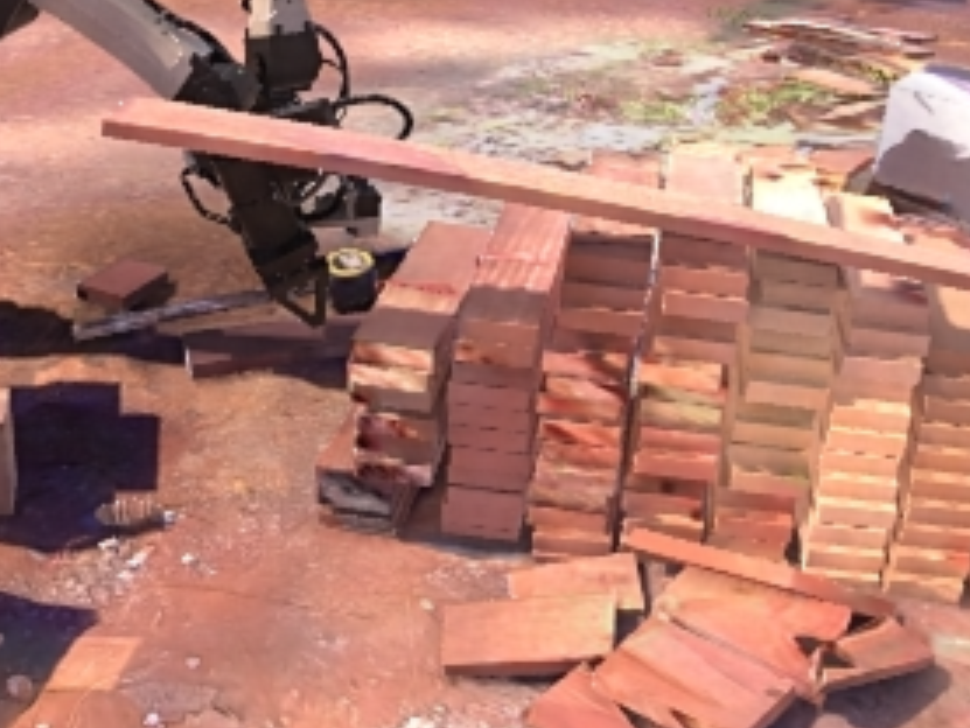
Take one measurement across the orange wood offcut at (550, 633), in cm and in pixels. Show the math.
Real span ≈ 12.5 cm
Edge pixels: (444, 641), (616, 629)
Apparent span = √((616 - 444)² + (641 - 629)²) = 172 px
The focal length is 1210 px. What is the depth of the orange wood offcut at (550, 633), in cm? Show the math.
Distance from the camera = focal length × real span / apparent span = 1210 × 12.5 / 172 = 87.9 cm
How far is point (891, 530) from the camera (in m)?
0.979
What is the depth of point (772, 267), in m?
0.907
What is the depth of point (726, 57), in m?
2.687
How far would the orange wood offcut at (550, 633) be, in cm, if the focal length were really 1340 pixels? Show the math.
Distance from the camera = focal length × real span / apparent span = 1340 × 12.5 / 172 = 97.4 cm
